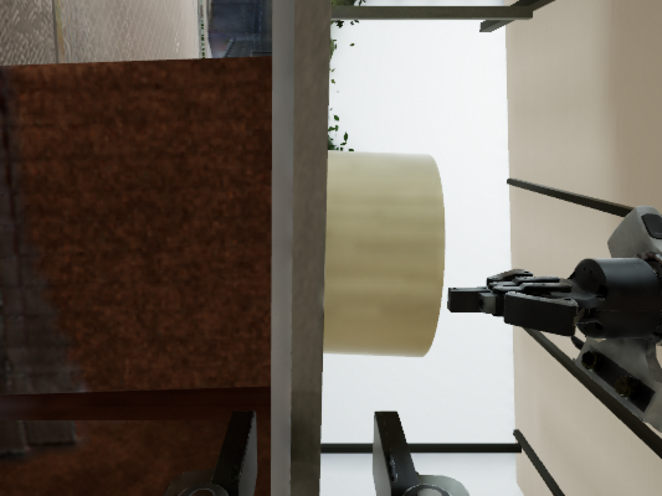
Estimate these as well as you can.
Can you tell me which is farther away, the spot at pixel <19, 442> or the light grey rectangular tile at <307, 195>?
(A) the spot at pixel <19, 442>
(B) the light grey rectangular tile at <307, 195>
(A) the spot at pixel <19, 442>
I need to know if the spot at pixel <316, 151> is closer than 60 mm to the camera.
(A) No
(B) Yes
(A) No
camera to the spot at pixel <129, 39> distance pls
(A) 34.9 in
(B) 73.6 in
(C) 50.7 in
(A) 34.9 in
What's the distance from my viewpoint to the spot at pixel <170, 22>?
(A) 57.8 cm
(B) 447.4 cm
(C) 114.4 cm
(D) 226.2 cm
(C) 114.4 cm
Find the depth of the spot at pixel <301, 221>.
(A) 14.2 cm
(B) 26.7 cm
(A) 14.2 cm
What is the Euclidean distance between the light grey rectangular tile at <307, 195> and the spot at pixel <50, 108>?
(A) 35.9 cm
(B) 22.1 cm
(B) 22.1 cm
